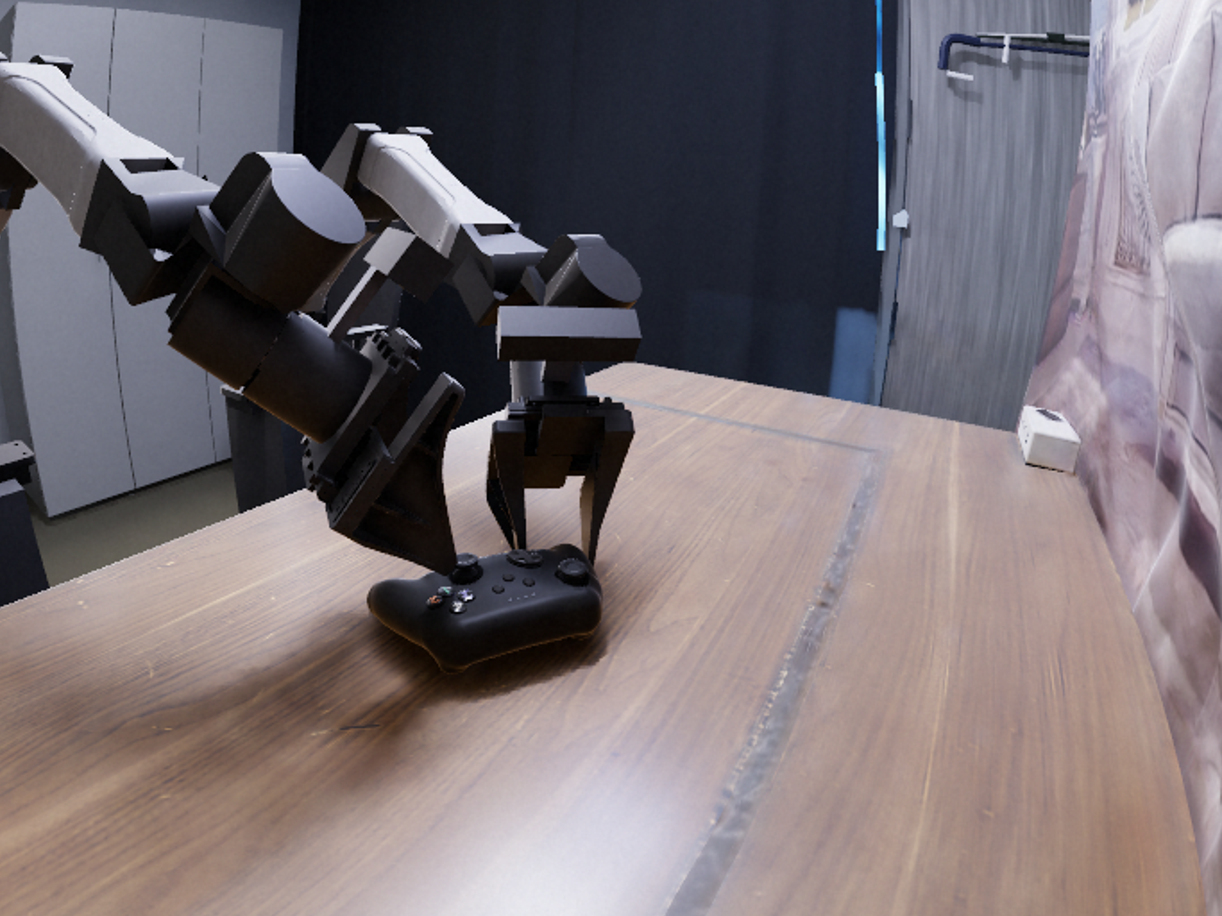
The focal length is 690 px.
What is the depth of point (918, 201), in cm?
188.7
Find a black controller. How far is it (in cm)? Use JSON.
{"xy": [475, 625], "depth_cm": 37.1}
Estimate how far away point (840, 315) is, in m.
2.049
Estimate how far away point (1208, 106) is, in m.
0.280
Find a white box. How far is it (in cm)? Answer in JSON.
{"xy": [1042, 446], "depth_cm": 71.5}
